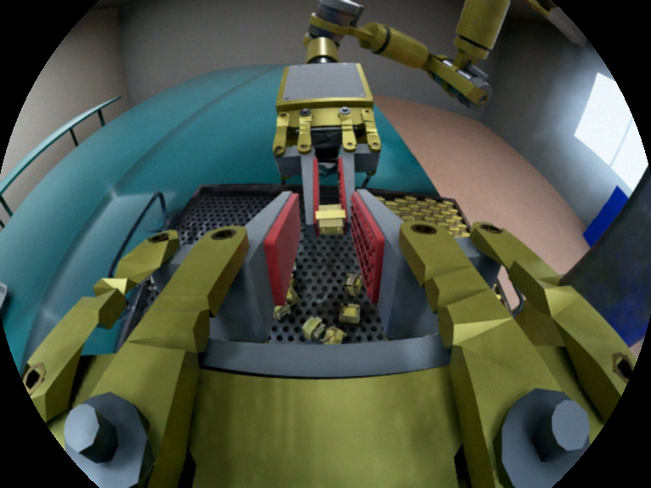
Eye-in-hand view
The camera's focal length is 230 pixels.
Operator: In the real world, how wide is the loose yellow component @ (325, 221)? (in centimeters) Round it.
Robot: about 2 cm
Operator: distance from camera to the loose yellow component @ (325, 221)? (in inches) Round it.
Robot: about 5 in
